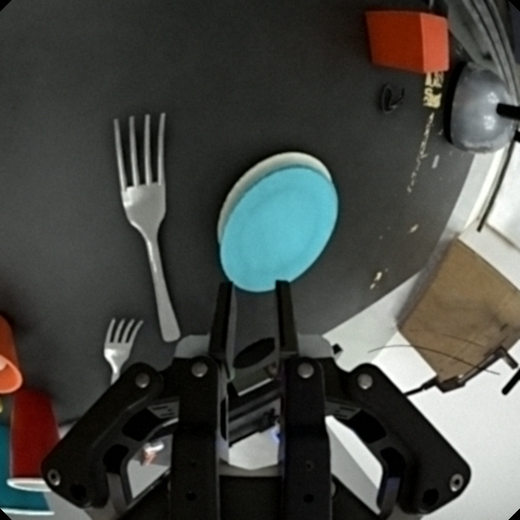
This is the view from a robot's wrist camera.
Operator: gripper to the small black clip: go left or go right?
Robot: right
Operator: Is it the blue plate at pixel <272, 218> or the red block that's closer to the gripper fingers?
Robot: blue plate
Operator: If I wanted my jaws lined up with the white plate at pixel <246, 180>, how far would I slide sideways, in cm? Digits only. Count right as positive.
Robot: -0.6
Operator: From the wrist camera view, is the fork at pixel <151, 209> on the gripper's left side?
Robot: yes
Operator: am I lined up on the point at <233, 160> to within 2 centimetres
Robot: no
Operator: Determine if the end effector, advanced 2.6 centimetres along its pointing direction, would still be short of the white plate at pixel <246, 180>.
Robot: yes
